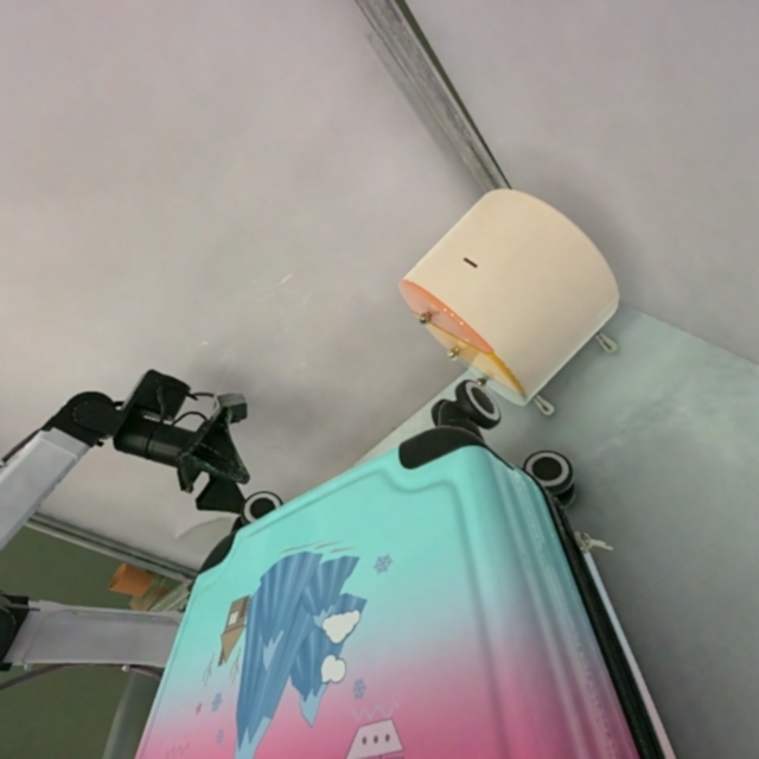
**Check whether the white small cabinet at <510, 294> measures more than 10 cm from side to side.**
Yes

**Camera distance of the white small cabinet at <510, 294>? Roughly is fine.**
43 cm

